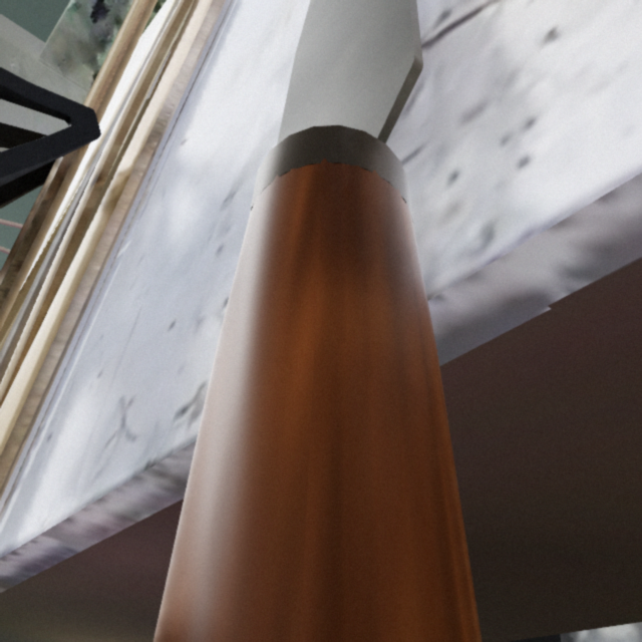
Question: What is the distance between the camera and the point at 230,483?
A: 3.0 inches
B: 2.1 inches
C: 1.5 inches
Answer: A

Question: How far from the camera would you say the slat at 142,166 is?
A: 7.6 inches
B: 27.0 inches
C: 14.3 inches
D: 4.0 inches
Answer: C

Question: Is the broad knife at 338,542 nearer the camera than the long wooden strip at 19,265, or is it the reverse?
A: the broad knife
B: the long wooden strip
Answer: A

